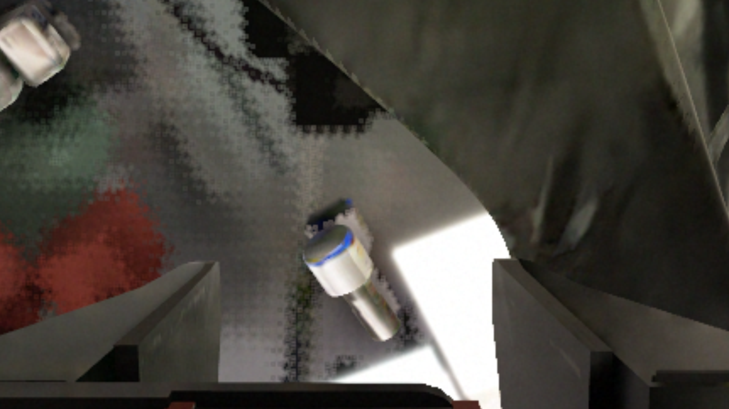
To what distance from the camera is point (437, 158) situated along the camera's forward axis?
27.6 centimetres

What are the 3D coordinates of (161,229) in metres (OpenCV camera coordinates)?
(-0.058, 0.007, 0.285)

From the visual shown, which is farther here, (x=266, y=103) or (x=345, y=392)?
(x=266, y=103)

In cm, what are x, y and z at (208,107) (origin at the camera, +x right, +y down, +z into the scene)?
(-4.2, -2.6, 26.7)

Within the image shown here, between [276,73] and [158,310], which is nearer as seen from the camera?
[158,310]

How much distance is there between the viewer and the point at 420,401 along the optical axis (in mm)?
99

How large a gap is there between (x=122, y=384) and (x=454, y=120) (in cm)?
17.8

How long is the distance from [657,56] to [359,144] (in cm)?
8.1

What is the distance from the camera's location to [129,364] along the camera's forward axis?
0.388 ft

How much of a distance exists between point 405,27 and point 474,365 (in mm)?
112

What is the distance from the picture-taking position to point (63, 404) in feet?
0.316

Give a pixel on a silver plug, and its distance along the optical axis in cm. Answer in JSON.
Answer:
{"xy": [339, 267], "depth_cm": 27.3}

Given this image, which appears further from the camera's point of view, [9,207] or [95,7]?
[9,207]

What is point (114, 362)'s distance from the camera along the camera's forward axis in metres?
0.118

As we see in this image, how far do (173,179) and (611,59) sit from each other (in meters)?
0.122

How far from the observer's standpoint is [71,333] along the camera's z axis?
0.125 metres

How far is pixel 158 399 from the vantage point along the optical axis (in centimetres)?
9.7

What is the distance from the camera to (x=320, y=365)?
30.9 cm
